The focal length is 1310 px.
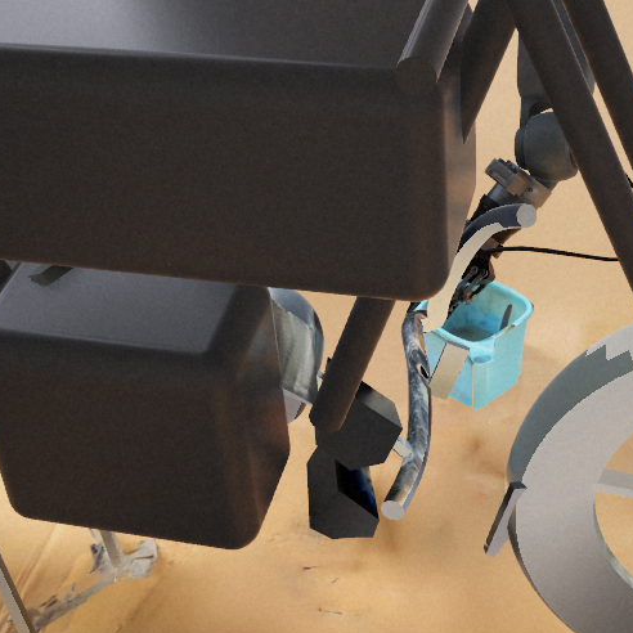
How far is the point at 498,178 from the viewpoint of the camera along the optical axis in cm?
168.4

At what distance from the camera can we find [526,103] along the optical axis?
175.6cm

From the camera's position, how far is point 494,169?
5.539 ft

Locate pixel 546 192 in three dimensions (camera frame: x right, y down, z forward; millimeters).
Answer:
(306, -165, 1738)

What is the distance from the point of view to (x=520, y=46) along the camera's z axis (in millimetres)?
1755

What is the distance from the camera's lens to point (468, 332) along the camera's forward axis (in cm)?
197.8

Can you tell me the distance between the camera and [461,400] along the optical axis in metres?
1.935

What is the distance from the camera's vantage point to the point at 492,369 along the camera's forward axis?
1889mm

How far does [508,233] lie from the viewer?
175.2cm

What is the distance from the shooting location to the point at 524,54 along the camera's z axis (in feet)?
5.738
